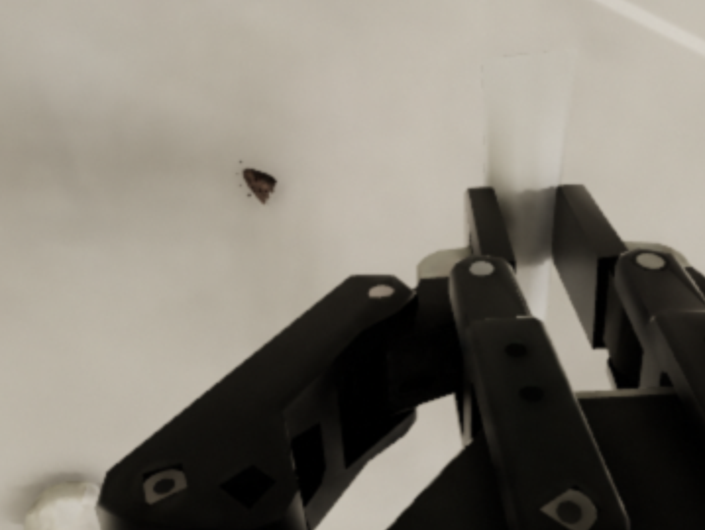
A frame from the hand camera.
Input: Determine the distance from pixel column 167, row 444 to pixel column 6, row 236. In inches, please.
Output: 8.5
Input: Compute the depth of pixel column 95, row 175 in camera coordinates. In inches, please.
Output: 10.3
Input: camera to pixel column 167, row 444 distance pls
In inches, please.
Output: 3.7
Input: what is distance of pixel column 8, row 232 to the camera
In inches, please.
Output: 11.0
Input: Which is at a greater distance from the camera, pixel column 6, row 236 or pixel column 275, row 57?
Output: pixel column 6, row 236
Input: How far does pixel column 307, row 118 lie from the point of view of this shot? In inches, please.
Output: 9.6
